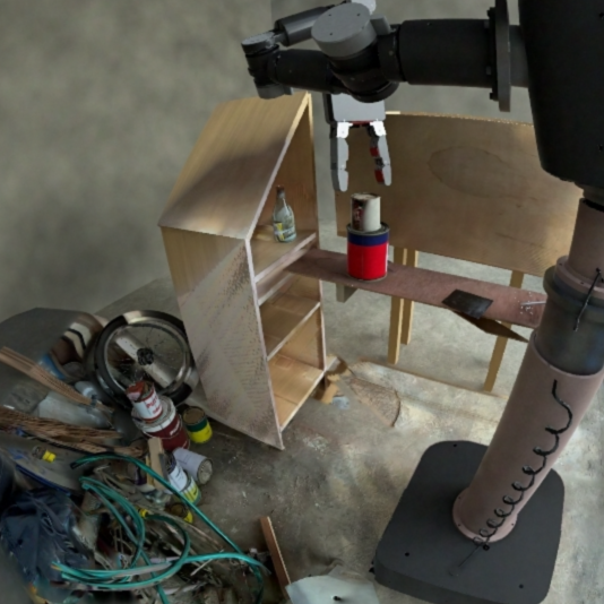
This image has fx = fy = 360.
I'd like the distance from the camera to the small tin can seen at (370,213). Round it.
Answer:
Roughly 0.81 m.
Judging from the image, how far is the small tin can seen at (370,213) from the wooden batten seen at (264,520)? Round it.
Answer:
Roughly 1.03 m.
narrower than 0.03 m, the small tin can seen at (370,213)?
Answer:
No.
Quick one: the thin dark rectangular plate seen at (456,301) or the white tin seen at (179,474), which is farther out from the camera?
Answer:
The white tin.
